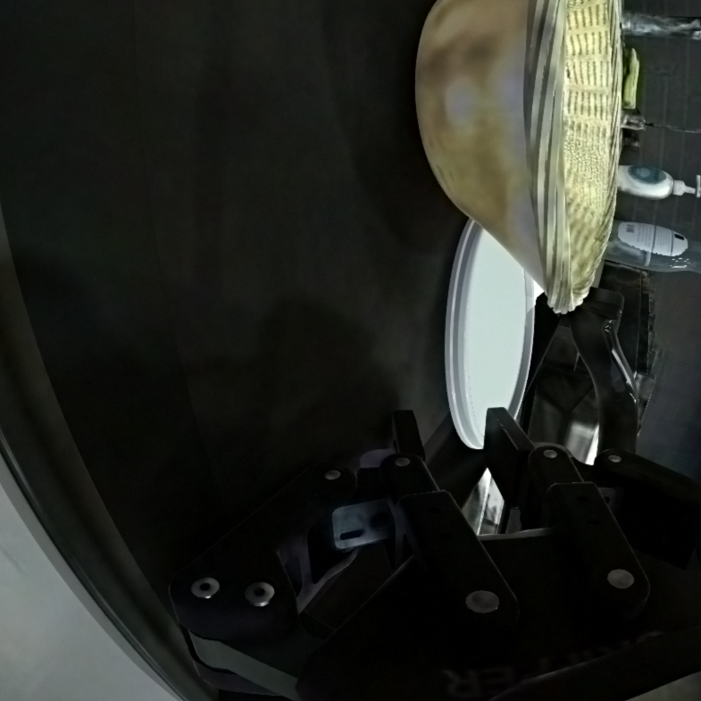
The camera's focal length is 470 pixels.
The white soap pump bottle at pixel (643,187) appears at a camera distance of 67.6 centimeters.
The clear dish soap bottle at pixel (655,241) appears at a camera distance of 59.0 centimeters.
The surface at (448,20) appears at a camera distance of 10.0 centimeters.
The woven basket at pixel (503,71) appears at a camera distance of 8.3 centimeters.
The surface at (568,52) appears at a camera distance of 21.5 centimeters.
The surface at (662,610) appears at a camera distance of 6.1 centimeters.
